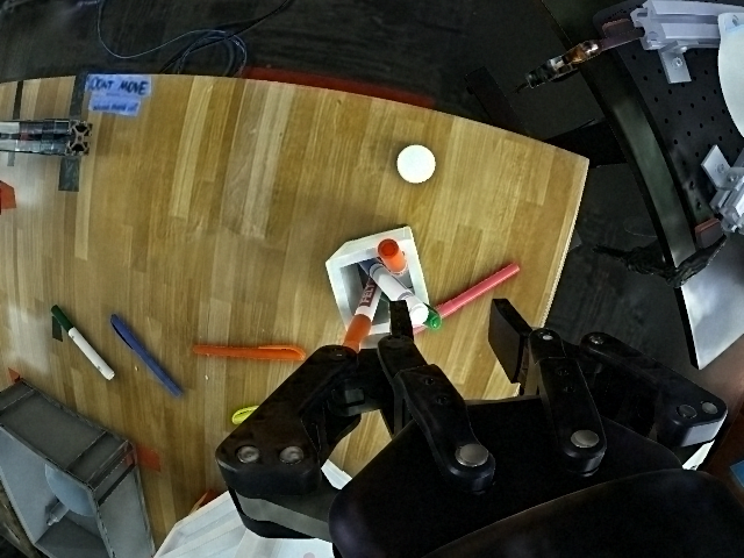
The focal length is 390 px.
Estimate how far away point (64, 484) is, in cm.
39.2
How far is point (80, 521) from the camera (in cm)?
56.2
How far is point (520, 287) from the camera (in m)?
0.38
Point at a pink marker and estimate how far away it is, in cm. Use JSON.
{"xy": [471, 292], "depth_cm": 37.3}
